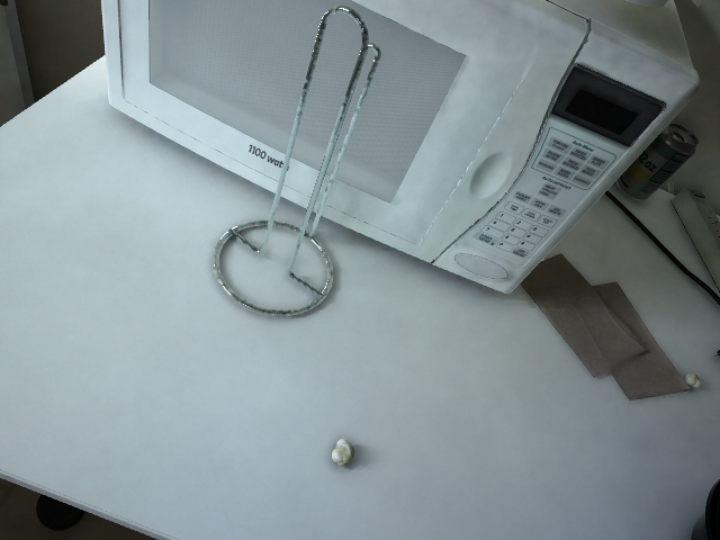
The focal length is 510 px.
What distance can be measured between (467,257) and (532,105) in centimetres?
19.3

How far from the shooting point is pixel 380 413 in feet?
1.609

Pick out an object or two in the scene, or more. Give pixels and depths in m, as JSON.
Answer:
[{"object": "silver kitchen paper stand", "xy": [309, 74], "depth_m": 0.393}, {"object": "brown napkin", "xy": [647, 384], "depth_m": 0.621}, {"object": "black power cord", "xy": [689, 272], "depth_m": 0.789}, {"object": "flat brown rectangle", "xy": [591, 318], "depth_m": 0.658}]

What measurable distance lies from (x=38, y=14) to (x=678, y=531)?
1.342 metres

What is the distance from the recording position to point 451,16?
16.01 inches

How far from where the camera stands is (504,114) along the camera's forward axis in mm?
452

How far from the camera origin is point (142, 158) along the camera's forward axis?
1.957ft

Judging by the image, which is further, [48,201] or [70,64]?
[70,64]

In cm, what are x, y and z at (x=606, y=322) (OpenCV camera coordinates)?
(31.9, 6.8, 66.3)

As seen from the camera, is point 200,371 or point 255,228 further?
point 255,228

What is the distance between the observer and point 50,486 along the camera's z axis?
37.3 cm

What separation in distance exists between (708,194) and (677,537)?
26.43 inches

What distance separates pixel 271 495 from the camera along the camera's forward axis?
41.6 centimetres

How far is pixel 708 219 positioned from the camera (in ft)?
2.789

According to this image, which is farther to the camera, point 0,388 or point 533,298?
point 533,298

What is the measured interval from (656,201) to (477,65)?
642 mm

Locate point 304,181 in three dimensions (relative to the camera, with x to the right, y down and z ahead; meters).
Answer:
(-0.062, -0.099, 0.573)

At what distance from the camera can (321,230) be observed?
2.014 ft
